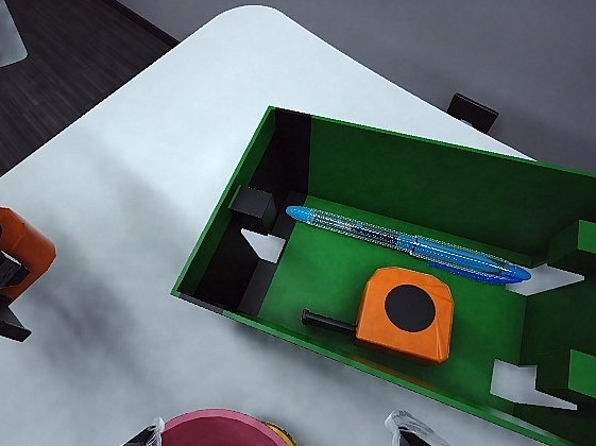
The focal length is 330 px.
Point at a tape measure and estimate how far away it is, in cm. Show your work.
Pixel: (398, 311)
Edge pixels: (370, 350), (395, 266)
Apparent span = √((395 − 370)² + (350 − 266)²) = 88 px
Actual span ≈ 4.9 cm
Depth = focal length × actual span ÷ apparent span = 330 × 4.9 ÷ 88 = 18.4 cm
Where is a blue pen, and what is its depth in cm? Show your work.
Pixel: (340, 222)
Edge pixels: (286, 208), (414, 245)
Apparent span = √((414 − 286)² + (245 − 208)²) = 133 px
Actual span ≈ 8.6 cm
Depth = focal length × actual span ÷ apparent span = 330 × 8.6 ÷ 133 = 21.3 cm
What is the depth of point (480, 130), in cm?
63.1
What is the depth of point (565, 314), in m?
0.168
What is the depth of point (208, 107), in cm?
30.2
